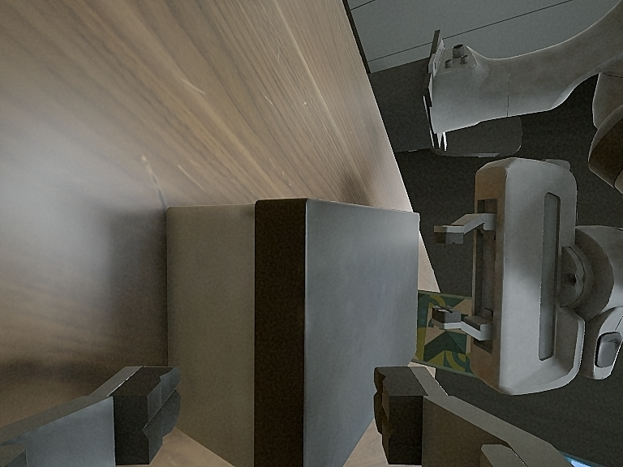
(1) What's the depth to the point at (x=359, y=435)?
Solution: about 13.8 centimetres
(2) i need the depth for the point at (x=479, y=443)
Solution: about 5.9 centimetres
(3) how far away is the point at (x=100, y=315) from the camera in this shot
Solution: about 11.9 centimetres
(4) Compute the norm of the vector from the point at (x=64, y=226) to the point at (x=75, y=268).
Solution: about 1.6 centimetres
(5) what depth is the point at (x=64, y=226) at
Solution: about 10.8 centimetres
